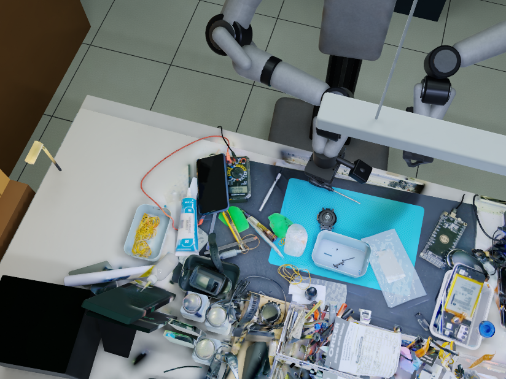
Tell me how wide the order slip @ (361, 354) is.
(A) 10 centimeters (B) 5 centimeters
(A)
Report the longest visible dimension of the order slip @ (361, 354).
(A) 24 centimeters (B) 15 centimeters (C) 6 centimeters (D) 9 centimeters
(B)
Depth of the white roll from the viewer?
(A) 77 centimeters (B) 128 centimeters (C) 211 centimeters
(B)
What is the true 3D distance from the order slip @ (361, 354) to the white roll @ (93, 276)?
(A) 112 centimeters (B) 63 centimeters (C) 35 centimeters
(B)
